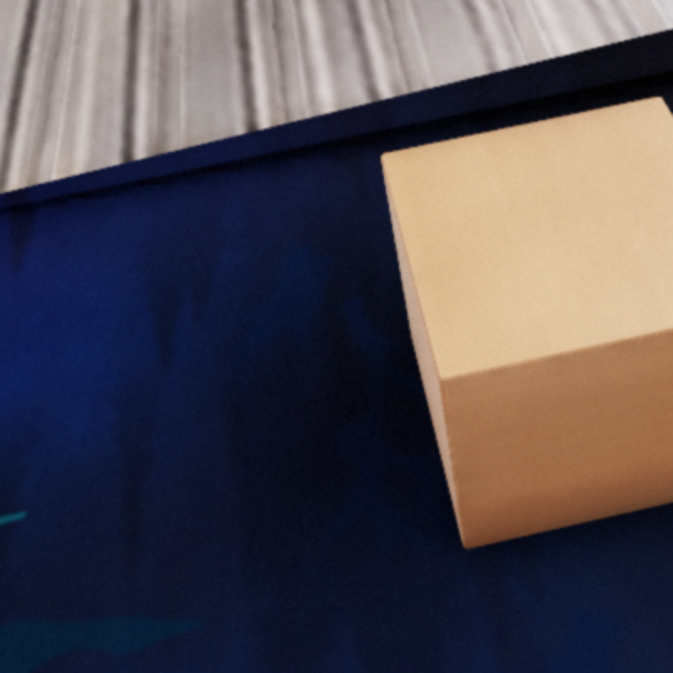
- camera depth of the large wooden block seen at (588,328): 16.3 centimetres
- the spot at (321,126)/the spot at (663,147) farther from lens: The spot at (321,126)
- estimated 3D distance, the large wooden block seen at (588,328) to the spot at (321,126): 14.9 centimetres
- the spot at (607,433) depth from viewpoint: 18.1 centimetres
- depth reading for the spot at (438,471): 21.9 centimetres
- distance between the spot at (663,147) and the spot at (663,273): 3.3 centimetres
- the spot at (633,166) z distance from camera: 18.6 centimetres
